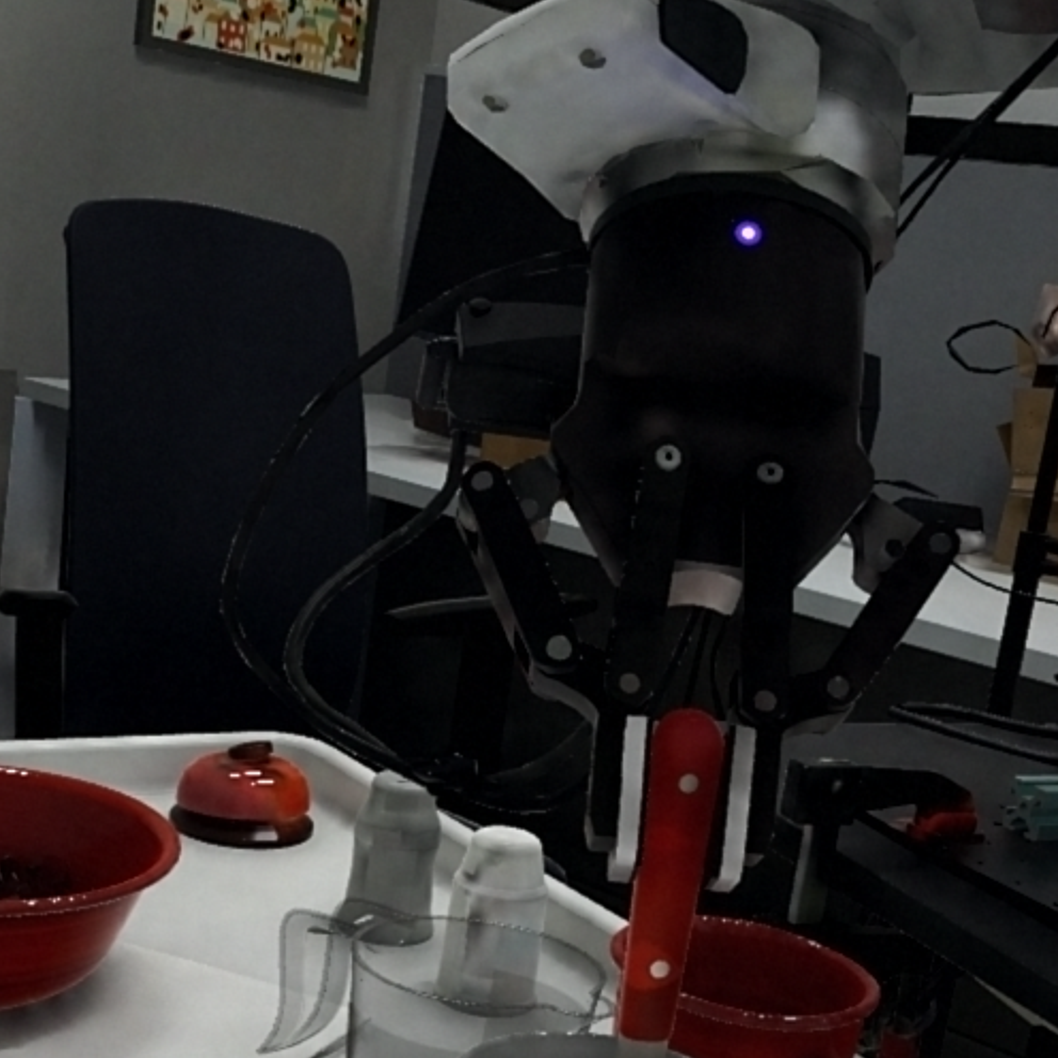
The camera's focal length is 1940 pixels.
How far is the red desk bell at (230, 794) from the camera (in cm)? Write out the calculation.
Real span ≈ 6.5 cm
Endpoints: (174, 794), (309, 794)
Span in pixels = 309 − 174 = 135 px
Depth = focal length × real span / span in pixels = 1940 × 6.5 / 135 = 93.4 cm
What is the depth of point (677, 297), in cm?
48.2
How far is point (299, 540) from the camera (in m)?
2.207
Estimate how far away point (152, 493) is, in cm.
206.7
